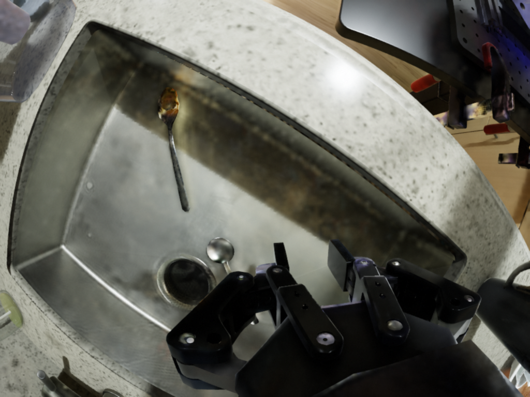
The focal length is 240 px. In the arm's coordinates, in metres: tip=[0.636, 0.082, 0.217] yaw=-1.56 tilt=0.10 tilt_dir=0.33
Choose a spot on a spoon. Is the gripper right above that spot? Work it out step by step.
Spoon: at (166, 110)
Spot straight below the gripper: (285, 210)
Gap right in the picture ≈ -0.171 m
Gap up in the picture ≈ 0.155 m
Picture right, in the arm's axes = (cos(yaw), sin(yaw)) = (cos(-1.56), sin(-1.56)) = (0.011, -1.000)
Picture up, in the arm's axes = (-sin(yaw), cos(yaw)) = (1.000, 0.011)
Move = gap right · picture right + gap up · picture up = -0.171 · (0.011, -1.000) + 0.155 · (1.000, 0.011) = (0.153, 0.173) m
Target = tip + move = (0.636, 0.082) + (0.153, 0.173) = (0.789, 0.255) m
Length of the move = √(0.153² + 0.173²) = 0.231 m
Lined up (within 0.02 m)? 0.231 ≥ 0.02, so no
